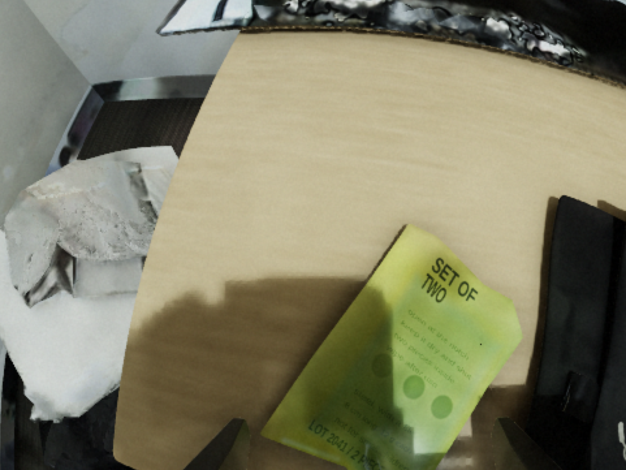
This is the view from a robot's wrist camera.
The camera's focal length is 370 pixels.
Taking the yellow-green packet at pixel 422,337 as the reference, the grey cloth at pixel 67,219 is farther away by 45.2 cm.
Of pixel 592,207 and pixel 55,457, the camera is farther from pixel 55,457.
Measured from the camera, pixel 603,292 is 11.6 cm away.
The direct distance between the yellow-green packet at pixel 422,337 and the grey cloth at pixel 67,219 works out to 66.9 cm.
